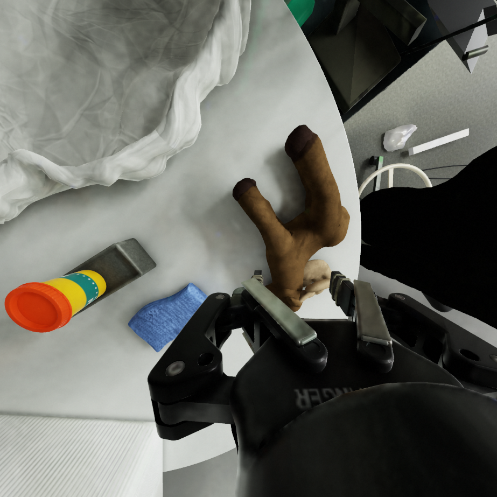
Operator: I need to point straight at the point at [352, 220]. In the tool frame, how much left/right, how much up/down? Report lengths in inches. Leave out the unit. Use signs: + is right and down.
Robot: 3.7, -1.8
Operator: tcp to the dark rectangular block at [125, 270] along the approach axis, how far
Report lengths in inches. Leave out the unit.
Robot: 2.1
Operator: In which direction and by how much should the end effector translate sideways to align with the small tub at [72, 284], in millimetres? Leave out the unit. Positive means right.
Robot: -229
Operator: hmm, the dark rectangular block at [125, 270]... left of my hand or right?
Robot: left
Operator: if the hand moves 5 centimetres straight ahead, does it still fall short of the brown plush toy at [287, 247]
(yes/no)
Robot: no
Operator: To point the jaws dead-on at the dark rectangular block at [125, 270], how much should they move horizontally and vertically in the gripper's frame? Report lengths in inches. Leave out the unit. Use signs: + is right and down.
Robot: -7.9, 0.4
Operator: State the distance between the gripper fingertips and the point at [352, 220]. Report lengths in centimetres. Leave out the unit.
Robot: 13.3
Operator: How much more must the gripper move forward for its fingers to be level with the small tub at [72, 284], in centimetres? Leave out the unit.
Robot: 2.0
